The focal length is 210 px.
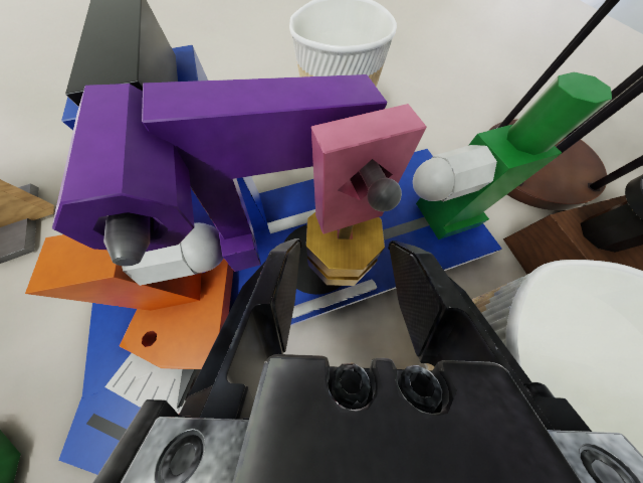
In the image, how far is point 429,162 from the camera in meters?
0.10

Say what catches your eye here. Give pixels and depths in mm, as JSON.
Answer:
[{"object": "white rounded cylinder", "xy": [460, 171], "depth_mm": 95}, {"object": "hanger", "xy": [348, 195], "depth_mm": 61}, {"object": "weight", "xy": [352, 280], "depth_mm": 101}]

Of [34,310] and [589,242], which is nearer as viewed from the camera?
[589,242]

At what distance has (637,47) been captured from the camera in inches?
11.20

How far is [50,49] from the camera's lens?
0.28 metres

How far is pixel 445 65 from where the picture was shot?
10.54 inches

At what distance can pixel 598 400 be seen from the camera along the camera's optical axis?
0.09 metres

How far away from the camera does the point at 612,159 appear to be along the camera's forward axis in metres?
0.20

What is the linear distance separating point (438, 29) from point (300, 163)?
0.42 m

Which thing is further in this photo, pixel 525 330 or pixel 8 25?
pixel 8 25

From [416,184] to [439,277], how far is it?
0.06 metres

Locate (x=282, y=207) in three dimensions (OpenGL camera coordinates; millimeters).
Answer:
(-31, 27, -165)

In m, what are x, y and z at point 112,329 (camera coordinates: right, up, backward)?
(-0.131, -0.055, -0.129)

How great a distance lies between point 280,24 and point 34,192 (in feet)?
1.21

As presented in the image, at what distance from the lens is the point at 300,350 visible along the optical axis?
0.443 feet

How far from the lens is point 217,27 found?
31.0 cm

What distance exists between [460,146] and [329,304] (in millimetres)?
208

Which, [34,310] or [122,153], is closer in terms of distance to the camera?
[122,153]
